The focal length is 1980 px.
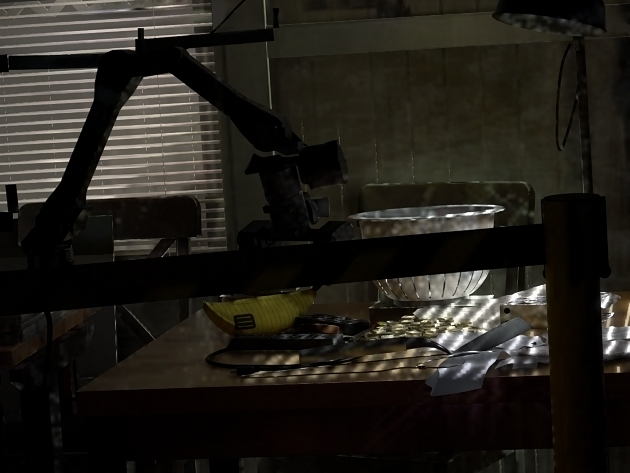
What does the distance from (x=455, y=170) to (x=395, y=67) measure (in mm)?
258

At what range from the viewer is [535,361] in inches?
107.57

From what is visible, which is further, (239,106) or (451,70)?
(451,70)

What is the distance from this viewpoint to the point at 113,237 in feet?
14.070

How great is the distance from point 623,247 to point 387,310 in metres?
1.106

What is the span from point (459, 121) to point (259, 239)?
4.323ft

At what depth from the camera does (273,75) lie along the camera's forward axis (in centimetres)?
432.5

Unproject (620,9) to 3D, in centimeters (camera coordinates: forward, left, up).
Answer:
(420.6, -64.9, 48.2)

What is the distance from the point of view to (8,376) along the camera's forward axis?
432.7 centimetres

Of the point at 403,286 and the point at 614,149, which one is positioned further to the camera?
the point at 614,149

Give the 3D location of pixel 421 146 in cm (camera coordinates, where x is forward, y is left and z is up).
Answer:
(430.2, -23.0, 19.5)

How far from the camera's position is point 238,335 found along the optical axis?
10.145ft

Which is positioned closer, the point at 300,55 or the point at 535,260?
the point at 535,260

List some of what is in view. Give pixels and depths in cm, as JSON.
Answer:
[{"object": "yellow pencil case", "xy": [275, 318], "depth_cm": 324.6}, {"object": "twisted metal wire", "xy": [420, 366], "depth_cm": 274.8}, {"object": "black spatula", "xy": [369, 348], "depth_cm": 287.7}, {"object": "barrier post", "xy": [579, 341], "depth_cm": 224.9}, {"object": "floor lamp", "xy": [561, 20], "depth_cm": 347.1}]

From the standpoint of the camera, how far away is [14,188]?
2.346m

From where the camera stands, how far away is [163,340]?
3266mm

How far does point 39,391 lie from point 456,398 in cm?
72.1

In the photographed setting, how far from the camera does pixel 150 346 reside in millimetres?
3204
